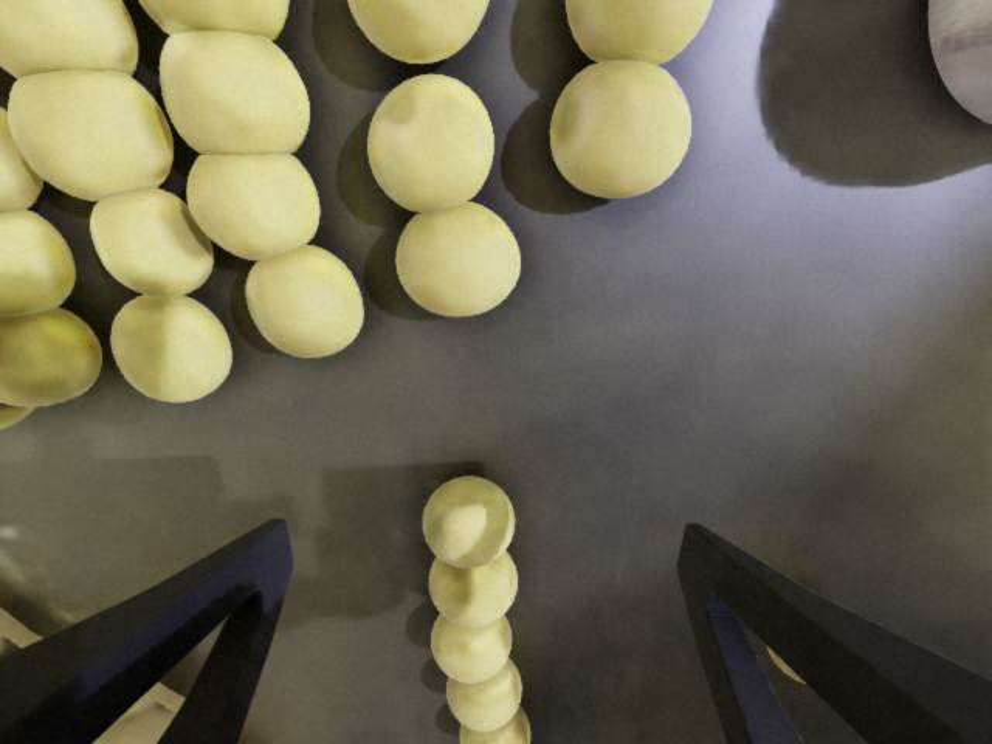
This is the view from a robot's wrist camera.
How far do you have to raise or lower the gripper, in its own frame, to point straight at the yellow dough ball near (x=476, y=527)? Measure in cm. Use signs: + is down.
3.1
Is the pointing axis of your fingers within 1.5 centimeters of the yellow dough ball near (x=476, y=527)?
no
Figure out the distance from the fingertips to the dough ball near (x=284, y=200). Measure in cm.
9.7
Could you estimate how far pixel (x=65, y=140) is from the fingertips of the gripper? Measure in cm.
13.4
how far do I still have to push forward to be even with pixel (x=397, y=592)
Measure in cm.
6.5
